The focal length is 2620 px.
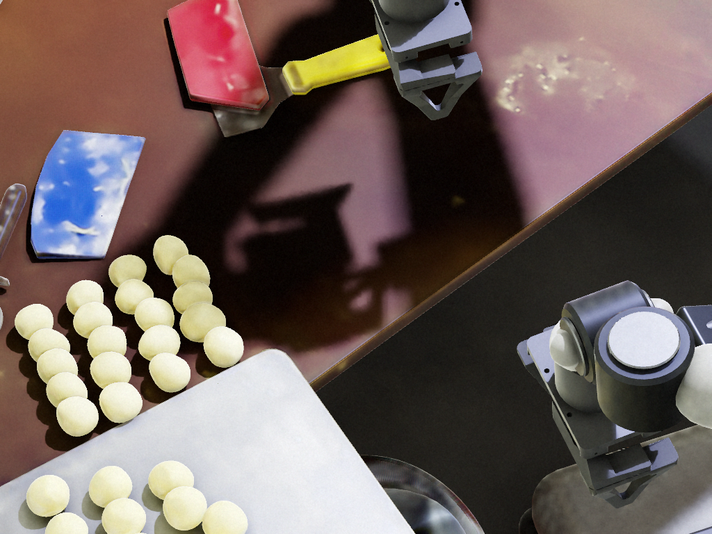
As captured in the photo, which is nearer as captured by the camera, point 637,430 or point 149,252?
point 637,430

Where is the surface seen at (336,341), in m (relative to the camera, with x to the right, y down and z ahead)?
(-0.016, 0.061, 2.150)

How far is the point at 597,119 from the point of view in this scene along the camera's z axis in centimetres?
227.4

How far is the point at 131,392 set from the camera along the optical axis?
82.79 inches

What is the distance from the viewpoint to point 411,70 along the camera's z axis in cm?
203.2

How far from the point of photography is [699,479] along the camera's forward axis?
276.2 cm

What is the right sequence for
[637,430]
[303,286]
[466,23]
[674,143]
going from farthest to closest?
[674,143], [303,286], [466,23], [637,430]

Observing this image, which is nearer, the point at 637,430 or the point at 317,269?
the point at 637,430

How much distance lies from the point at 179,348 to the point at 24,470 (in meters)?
0.165

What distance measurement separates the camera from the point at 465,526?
241.3cm

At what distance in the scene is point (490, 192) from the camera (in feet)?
7.325

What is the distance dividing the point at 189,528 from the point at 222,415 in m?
0.111

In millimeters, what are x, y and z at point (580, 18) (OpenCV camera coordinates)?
(200, -222, 2340)

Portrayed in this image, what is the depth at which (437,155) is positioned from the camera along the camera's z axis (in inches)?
88.88

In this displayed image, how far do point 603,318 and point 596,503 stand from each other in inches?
41.85

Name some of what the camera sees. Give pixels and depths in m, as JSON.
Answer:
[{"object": "dough ball", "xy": [153, 312], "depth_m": 2.140}, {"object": "blue dough scraper", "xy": [61, 202], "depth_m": 2.232}, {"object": "yellow handled putty knife", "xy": [366, 49], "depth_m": 2.310}, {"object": "red dough scraper", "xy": [226, 69], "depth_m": 2.306}]

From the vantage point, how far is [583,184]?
223.4 cm

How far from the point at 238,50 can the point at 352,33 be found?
0.104 metres
